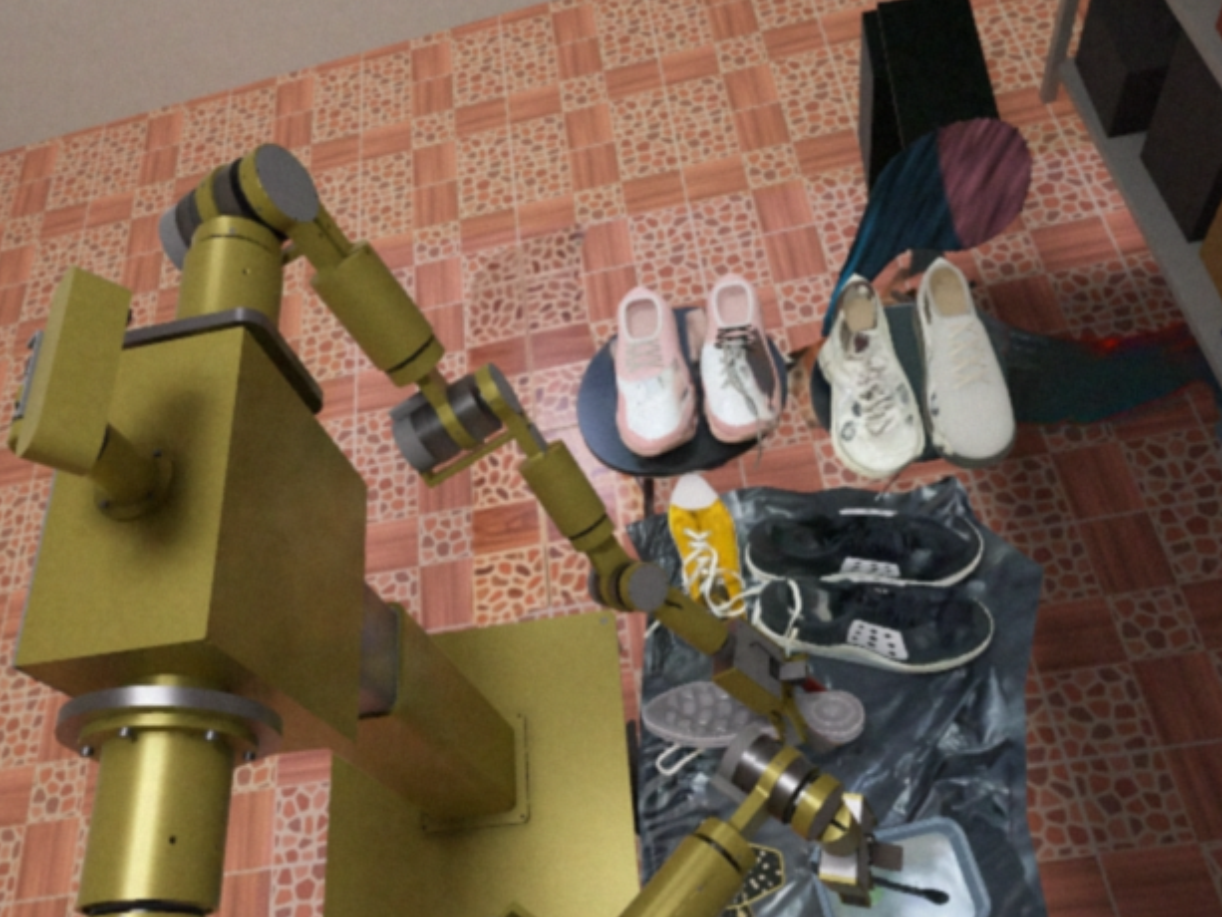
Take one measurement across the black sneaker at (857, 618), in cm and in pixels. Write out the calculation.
Physical size ≈ 31.7 cm
Endpoints: (757, 605), (990, 637)
Size in the image = √((990 - 757)² + (637 - 605)²) = 235 px
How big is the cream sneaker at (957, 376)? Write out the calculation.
Physical size ≈ 32.5 cm
Endpoints: (928, 269), (983, 468)
Size in the image = √((983 - 928)² + (468 - 269)²) = 206 px
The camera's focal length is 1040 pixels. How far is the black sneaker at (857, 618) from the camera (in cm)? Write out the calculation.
Depth = focal length · physical size / size in the image = 1040 · 31.7 / 235 = 140.3 cm
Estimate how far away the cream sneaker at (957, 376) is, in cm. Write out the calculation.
Depth = focal length · physical size / size in the image = 1040 · 32.5 / 206 = 164.1 cm
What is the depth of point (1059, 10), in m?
2.23
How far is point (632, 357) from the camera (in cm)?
166.8
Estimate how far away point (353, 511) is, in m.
1.10
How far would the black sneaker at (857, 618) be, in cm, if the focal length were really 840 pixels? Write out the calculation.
Depth = focal length · physical size / size in the image = 840 · 31.7 / 235 = 113.3 cm
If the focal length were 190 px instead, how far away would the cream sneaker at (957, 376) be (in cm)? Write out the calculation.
Depth = focal length · physical size / size in the image = 190 · 32.5 / 206 = 30.0 cm
